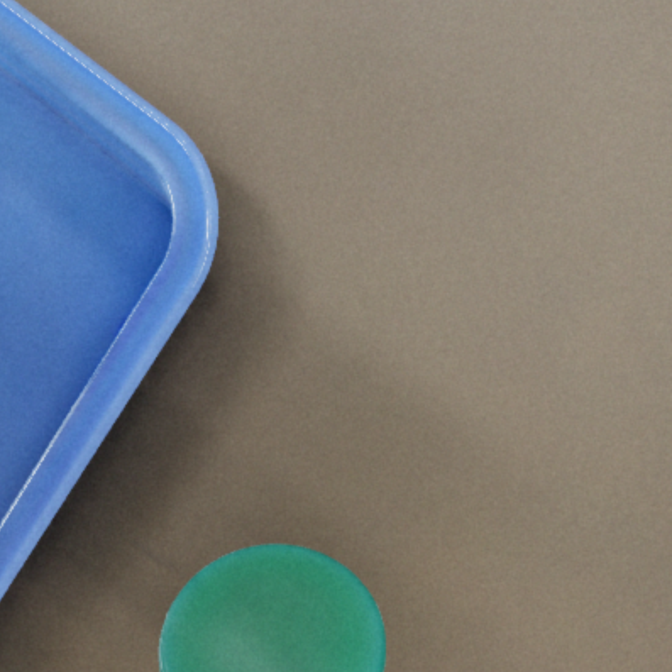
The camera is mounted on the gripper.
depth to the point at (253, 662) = 12.9 cm.
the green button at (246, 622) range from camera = 13.4 cm.
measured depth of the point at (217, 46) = 28.7 cm.
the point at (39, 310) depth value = 30.7 cm.
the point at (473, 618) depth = 25.9 cm.
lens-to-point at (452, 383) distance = 26.2 cm.
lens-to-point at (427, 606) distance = 26.3 cm.
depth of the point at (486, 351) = 25.8 cm.
